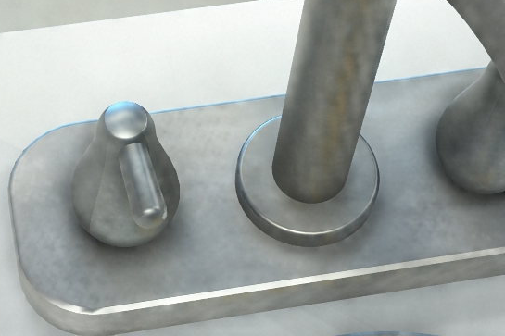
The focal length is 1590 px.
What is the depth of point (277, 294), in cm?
41.1
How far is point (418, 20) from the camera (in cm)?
47.1
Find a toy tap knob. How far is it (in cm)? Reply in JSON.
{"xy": [137, 180], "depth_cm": 37.1}
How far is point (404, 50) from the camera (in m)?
0.465
